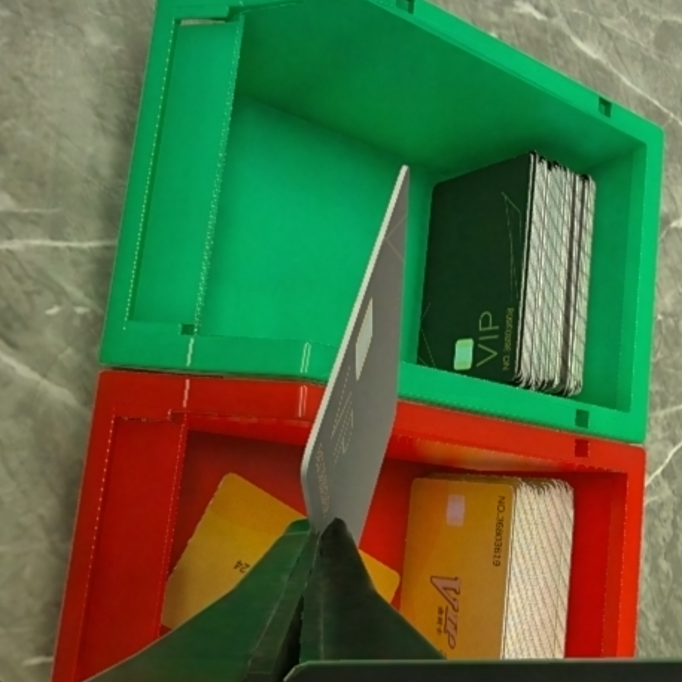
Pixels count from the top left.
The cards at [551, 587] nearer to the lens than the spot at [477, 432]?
Nope.
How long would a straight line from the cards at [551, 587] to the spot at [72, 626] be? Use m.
The distance is about 0.161 m.
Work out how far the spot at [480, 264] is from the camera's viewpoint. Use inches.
Roughly 12.2 in from the viewpoint.
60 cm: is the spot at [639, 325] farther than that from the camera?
Nope.
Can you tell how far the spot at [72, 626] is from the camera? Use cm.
About 22.2 cm from the camera.
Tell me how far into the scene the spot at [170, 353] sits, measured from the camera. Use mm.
Around 230 mm.
